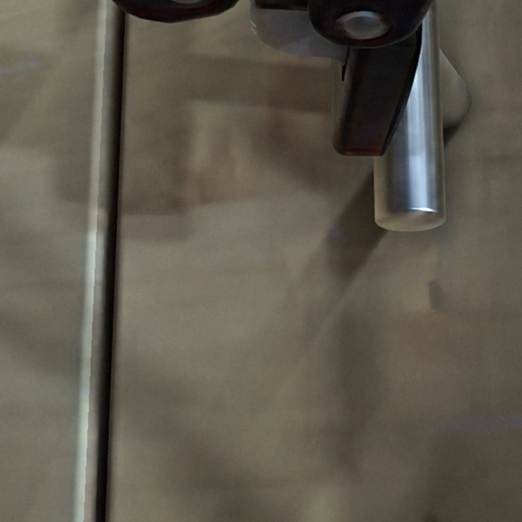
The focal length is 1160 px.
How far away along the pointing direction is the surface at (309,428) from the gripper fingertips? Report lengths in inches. 2.6
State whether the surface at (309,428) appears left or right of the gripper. left
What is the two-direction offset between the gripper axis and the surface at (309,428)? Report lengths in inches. 0.9 to the left / 1.5 down
